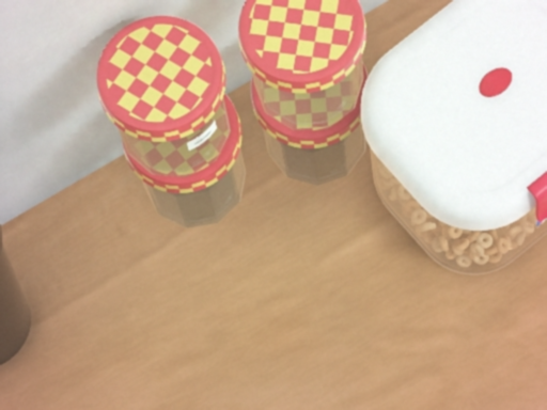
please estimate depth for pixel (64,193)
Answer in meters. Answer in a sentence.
Pixel (64,193) sits about 1.44 metres away.
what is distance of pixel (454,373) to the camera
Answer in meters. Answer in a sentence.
The camera is 1.38 metres from pixel (454,373).
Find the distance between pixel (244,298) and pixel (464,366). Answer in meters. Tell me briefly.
roughly 0.16 metres
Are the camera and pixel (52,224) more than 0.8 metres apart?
yep
